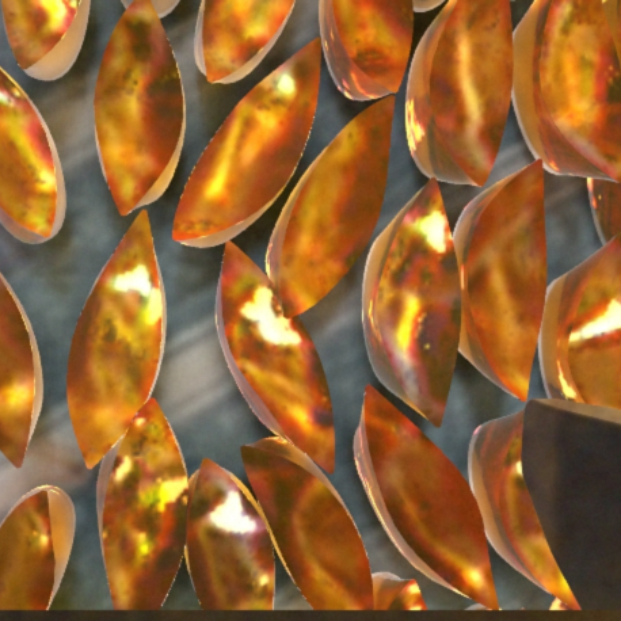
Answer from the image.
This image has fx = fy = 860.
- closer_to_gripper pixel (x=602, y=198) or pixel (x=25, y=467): pixel (x=25, y=467)
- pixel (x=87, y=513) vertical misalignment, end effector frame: down: 5.9 cm
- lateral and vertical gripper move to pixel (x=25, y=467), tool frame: left: 5.9 cm / down: 4.6 cm
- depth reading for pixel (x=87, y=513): 23.7 cm
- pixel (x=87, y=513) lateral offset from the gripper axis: left: 4.2 cm
